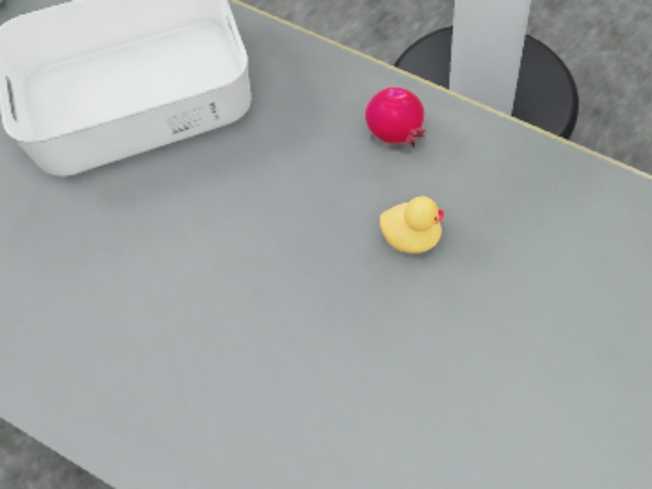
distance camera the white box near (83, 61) Estimated at 113.3 cm.
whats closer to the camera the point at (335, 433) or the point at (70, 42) It's the point at (335, 433).
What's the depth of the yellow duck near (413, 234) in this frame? The yellow duck near (413, 234) sits about 92.1 cm away.
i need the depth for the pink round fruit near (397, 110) 96.3 cm or so.
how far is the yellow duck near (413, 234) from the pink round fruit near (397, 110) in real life Around 15.9 cm, point to point.
